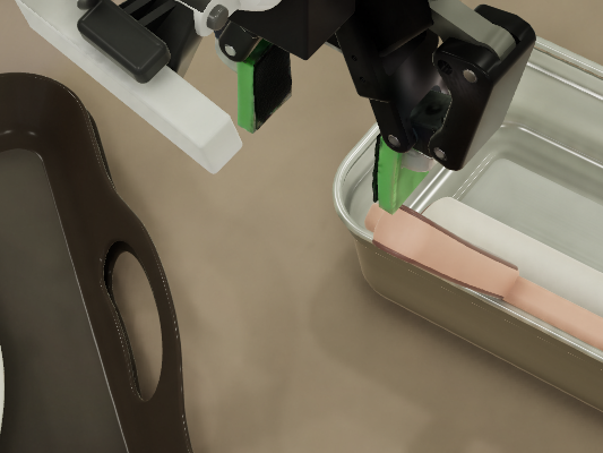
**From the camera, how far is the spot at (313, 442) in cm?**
Approximately 113.6cm.

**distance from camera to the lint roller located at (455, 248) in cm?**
Approximately 103.3cm.

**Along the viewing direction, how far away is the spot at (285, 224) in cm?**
Approximately 120.8cm.

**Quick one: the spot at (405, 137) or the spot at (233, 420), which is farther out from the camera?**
The spot at (233, 420).

